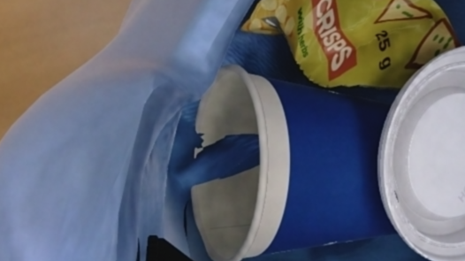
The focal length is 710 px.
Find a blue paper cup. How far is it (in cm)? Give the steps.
Pixel: (317, 169)
Opposite edges: (288, 82), (296, 249)
Size in pixels = sqrt((296 - 288)^2 + (249 - 82)^2) = 167 px
Actual size: about 7.1 cm
Depth = focal length * actual size / size in pixels = 710 * 7.1 / 167 = 30.2 cm
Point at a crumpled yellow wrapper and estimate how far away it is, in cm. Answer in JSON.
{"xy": [346, 0], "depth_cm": 30.6}
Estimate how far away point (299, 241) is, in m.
0.297
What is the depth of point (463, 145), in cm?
29.8
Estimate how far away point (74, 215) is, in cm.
9.8
